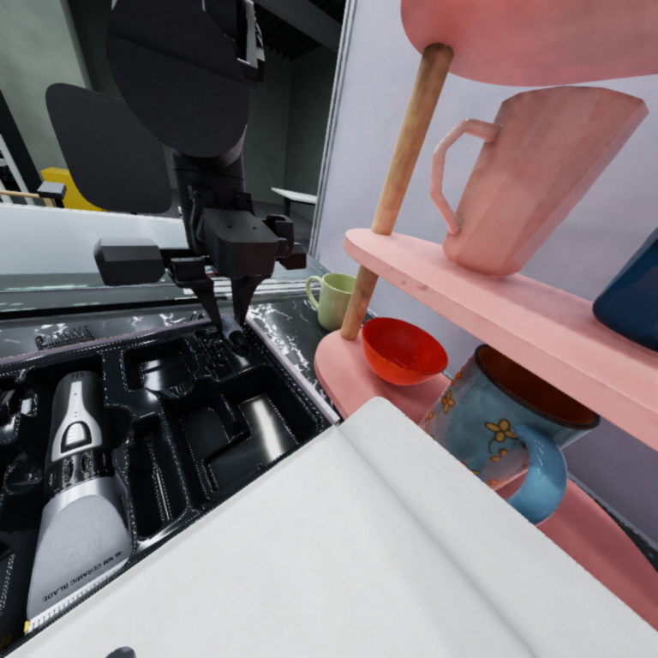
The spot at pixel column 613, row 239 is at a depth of 9.8 inches.
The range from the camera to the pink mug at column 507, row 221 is 6.6 inches.
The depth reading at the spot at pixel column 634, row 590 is 6.7 inches.
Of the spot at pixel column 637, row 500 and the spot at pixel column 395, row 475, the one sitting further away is the spot at pixel column 637, row 500.
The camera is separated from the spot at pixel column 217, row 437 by 8.3 inches.
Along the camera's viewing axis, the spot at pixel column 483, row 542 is 4.8 inches out.
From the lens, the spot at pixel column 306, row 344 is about 14.8 inches away.
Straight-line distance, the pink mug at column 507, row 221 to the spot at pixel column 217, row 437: 12.2 inches.
